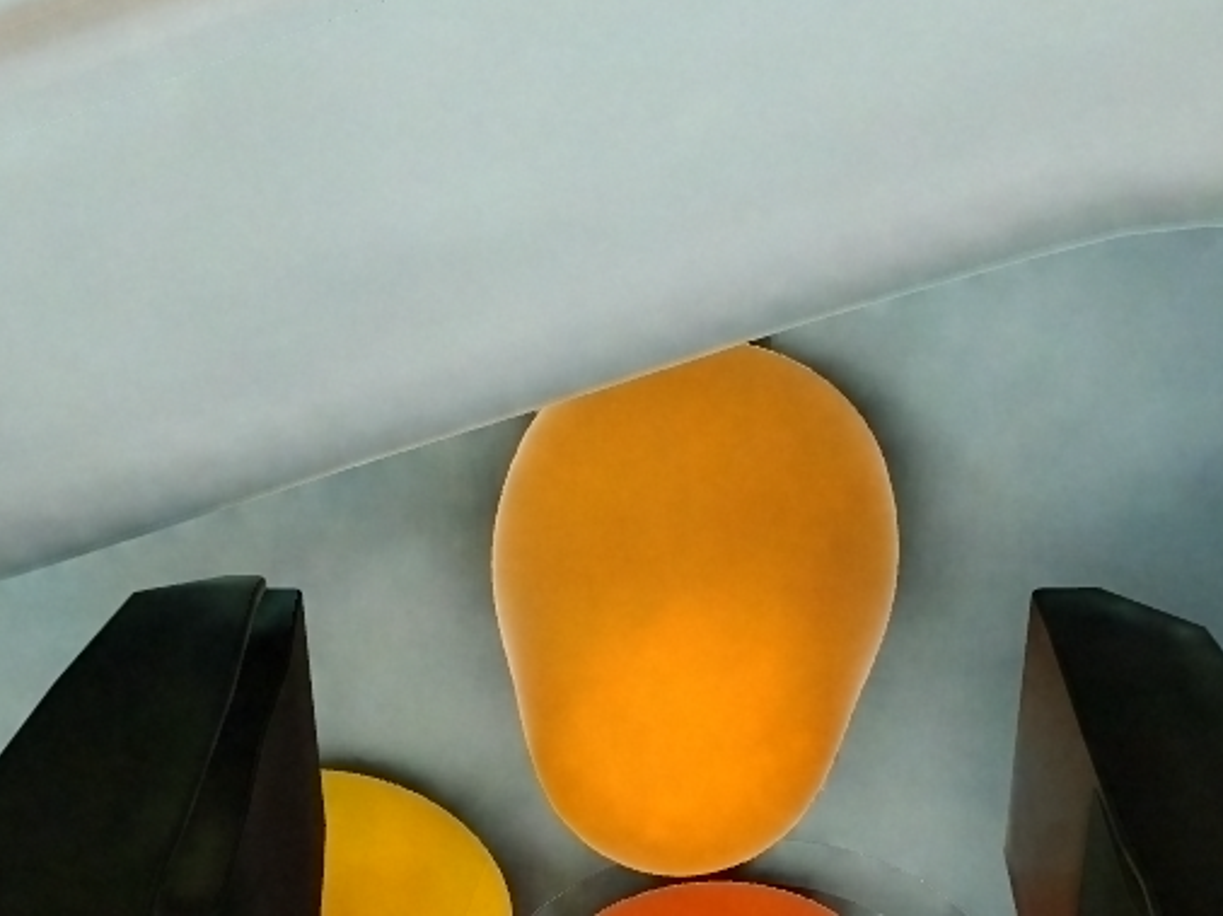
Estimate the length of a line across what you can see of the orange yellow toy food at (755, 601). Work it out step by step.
True span ≈ 3.1 cm
Edge pixels: (508, 661), (896, 567)
Span in the image = sqrt((896 - 508)^2 + (661 - 567)^2) = 399 px
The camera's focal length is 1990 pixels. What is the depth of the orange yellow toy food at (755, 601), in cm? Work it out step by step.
Depth = focal length * true span / span in the image = 1990 * 3.1 / 399 = 15.5 cm
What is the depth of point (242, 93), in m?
0.091
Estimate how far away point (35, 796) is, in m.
0.114
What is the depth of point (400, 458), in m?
0.164
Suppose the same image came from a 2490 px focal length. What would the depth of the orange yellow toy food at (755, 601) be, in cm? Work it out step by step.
Depth = focal length * true span / span in the image = 2490 * 3.1 / 399 = 19.3 cm
